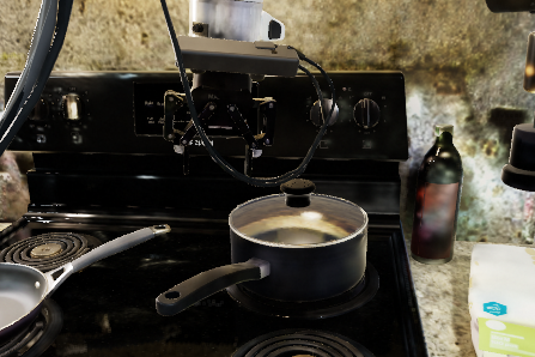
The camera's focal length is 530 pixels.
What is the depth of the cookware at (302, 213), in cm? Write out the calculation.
Physical span: about 20.1 cm
Edge pixels: (231, 213), (365, 213)
Span in pixels = 365 - 231 = 134 px
Distance = focal length * physical span / span in pixels = 530 * 20.1 / 134 = 79.5 cm
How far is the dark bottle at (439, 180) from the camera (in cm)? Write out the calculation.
Physical span: about 24.2 cm
Edge pixels: (431, 264), (444, 131)
Span in pixels = sqrt((444 - 431)^2 + (264 - 131)^2) = 134 px
Distance = focal length * physical span / span in pixels = 530 * 24.2 / 134 = 95.7 cm
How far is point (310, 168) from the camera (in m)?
1.020
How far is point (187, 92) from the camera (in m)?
0.502
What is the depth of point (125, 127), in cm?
98.1
